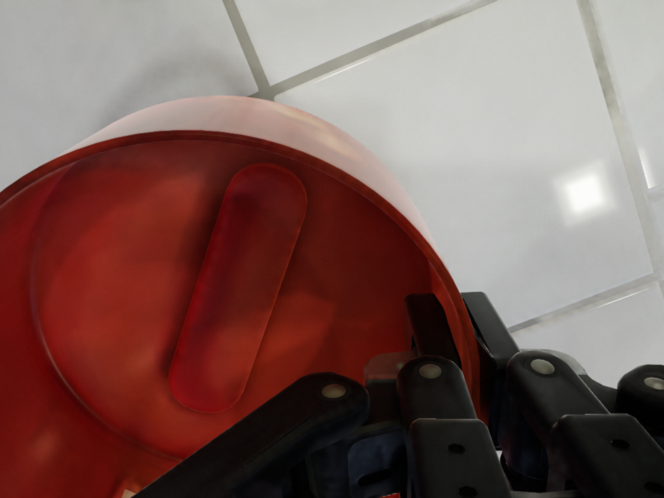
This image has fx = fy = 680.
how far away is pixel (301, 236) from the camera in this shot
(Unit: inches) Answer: 7.5 in
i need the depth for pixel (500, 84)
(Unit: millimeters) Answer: 226 mm
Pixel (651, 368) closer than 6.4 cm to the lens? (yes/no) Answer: no
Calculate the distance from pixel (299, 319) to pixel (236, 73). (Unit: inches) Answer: 3.3 in
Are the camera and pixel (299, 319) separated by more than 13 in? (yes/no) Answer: no
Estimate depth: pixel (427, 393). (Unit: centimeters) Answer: 11.9 cm
